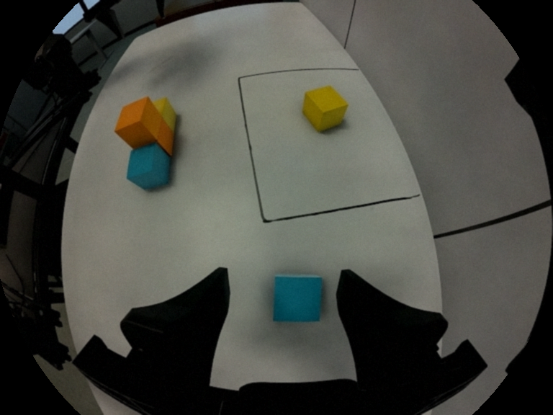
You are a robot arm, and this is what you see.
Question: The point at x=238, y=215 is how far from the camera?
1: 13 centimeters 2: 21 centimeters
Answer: 2

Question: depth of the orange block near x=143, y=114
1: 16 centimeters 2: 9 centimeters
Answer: 1

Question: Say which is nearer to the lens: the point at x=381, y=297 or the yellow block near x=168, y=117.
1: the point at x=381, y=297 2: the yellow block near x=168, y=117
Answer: 1

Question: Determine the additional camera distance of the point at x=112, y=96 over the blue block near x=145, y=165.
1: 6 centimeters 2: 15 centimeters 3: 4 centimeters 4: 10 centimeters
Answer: 4

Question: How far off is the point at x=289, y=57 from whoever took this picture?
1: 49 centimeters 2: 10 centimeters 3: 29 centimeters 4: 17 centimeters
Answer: 3

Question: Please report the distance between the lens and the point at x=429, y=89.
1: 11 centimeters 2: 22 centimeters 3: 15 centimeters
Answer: 3

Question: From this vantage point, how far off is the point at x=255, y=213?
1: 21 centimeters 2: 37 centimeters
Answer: 1

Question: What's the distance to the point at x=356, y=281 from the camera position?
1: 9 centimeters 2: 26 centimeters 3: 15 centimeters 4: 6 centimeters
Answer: 1

